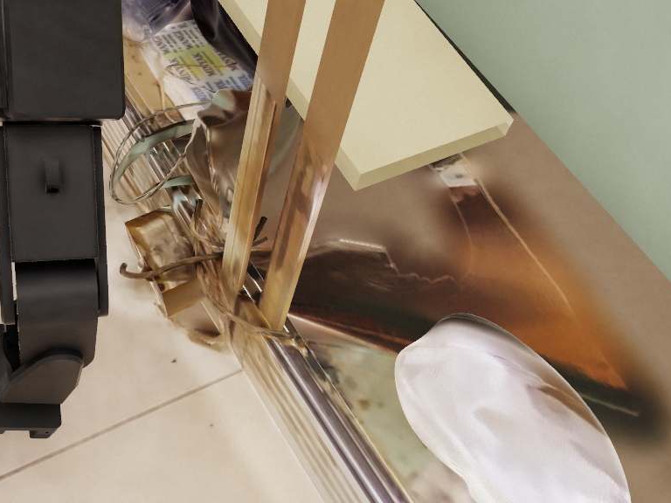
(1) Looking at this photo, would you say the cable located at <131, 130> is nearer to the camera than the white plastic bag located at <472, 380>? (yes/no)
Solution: no
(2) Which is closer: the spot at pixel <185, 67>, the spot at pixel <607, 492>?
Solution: spot at pixel <607, 492>
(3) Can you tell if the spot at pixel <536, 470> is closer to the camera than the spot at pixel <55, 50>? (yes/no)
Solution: no
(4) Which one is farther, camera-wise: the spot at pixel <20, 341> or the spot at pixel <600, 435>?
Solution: spot at pixel <600, 435>
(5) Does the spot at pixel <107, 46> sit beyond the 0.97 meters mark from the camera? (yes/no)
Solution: no
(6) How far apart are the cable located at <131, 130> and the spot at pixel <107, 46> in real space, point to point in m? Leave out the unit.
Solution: 0.372
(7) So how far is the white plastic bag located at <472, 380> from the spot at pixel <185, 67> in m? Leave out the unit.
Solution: 0.552
